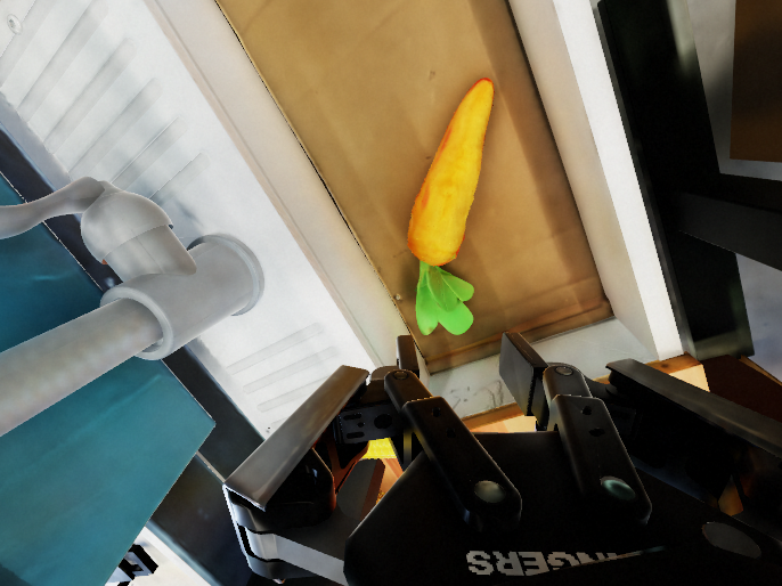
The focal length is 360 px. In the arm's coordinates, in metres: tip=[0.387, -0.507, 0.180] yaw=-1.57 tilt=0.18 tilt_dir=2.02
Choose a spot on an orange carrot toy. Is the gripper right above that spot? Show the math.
Orange carrot toy: pixel (447, 208)
Spot straight below the gripper: (453, 276)
Error right in the picture: about -0.007 m
Error up in the picture: about 0.053 m
Picture right, in the arm's axes = (cos(yaw), sin(yaw)) = (cos(-1.57), sin(-1.57)) = (0.001, -1.000)
Picture up, in the arm's axes = (-sin(yaw), cos(yaw)) = (1.000, 0.001)
Move = error right * picture right + error up * picture up = -0.007 * (0.001, -1.000) + 0.053 * (1.000, 0.001) = (0.053, 0.007) m
Goal = tip + move = (0.387, -0.507) + (0.053, 0.007) = (0.440, -0.500) m
Distance to move = sqrt(0.053^2 + 0.007^2) = 0.053 m
Lined up (within 0.02 m)? 0.053 >= 0.02, so no
